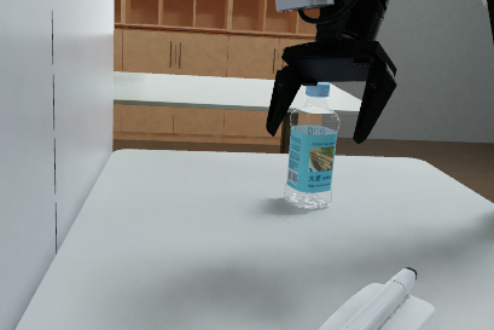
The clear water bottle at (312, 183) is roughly 2.4 inches across.
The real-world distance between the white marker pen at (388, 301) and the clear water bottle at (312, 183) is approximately 11.4 inches.
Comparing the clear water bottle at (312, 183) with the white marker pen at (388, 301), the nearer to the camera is the white marker pen.
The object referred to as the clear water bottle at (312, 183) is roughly 6.0 inches long.
